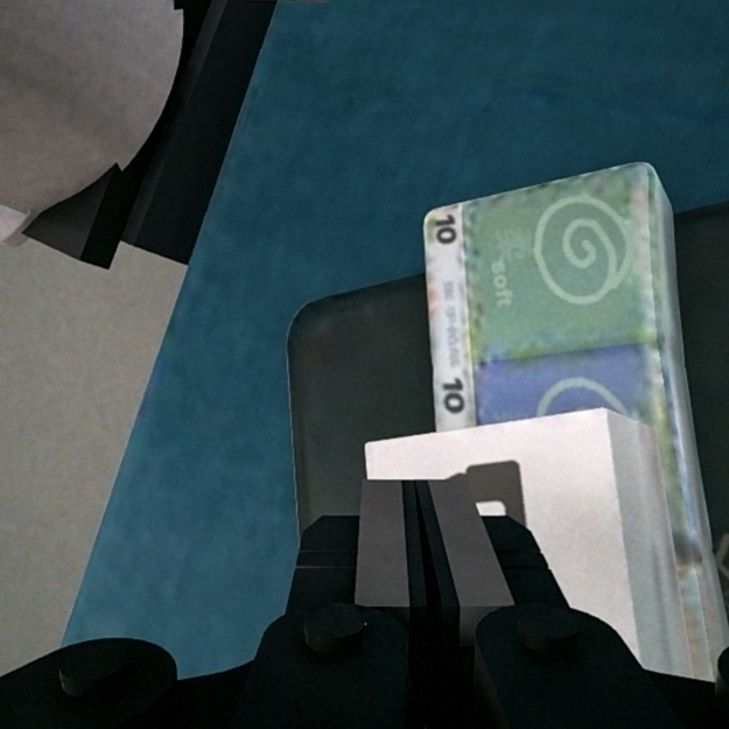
What depth does the camera see the spot at pixel (357, 509) at in cm?
=> 32.3 cm
Determine whether the spot at pixel (380, 645) or the spot at pixel (97, 97) is closer to the camera.
=> the spot at pixel (380, 645)
I'd like to know the distance between the spot at pixel (701, 275) and the spot at pixel (357, 509). Give it in cm.
=> 14.5 cm
